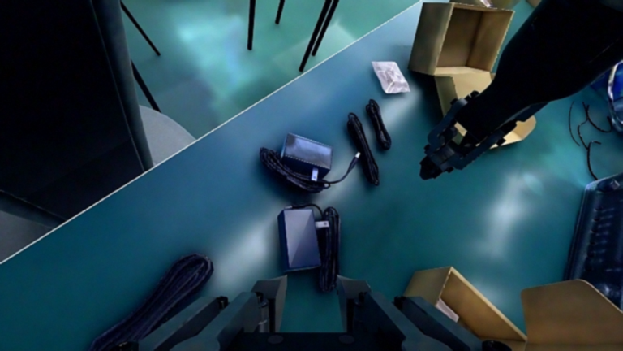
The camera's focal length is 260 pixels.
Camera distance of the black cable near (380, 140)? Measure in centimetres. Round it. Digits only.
37

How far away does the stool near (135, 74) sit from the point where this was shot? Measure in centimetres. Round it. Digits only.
80

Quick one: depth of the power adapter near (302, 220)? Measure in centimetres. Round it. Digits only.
26

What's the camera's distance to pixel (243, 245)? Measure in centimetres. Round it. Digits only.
26

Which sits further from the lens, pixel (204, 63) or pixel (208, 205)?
pixel (204, 63)

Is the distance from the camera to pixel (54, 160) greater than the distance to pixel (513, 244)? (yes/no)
No.

